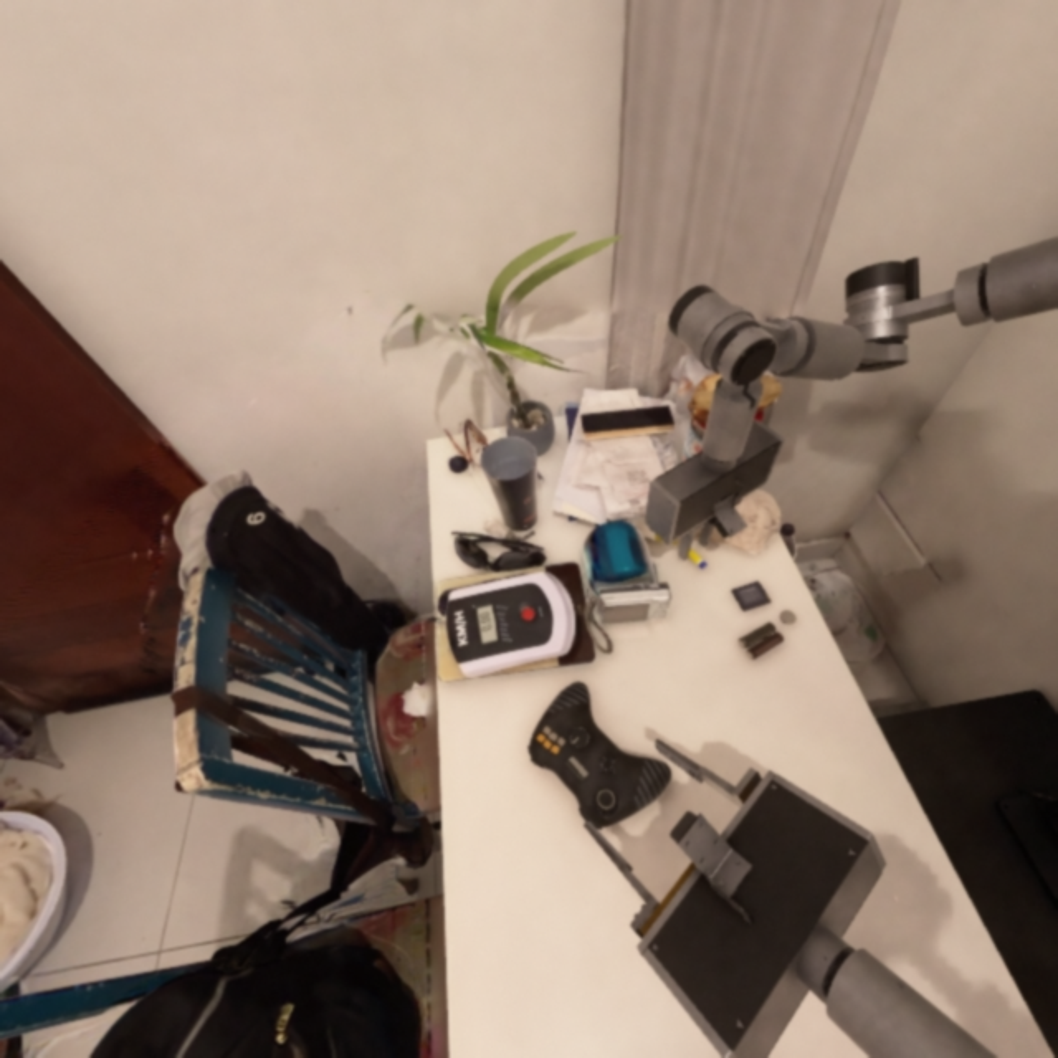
**Question:** Jaw opening for the tall dark cup in inches? Round it.
**Answer:** 3 inches.

**Question:** What's the z-distance of the black game controller from the camera in inches? Round it.
**Answer:** 21 inches.

**Question:** The tall dark cup @ (503, 468) is how far from the black game controller @ (615, 786) in inches? Round it.
**Answer:** 17 inches.

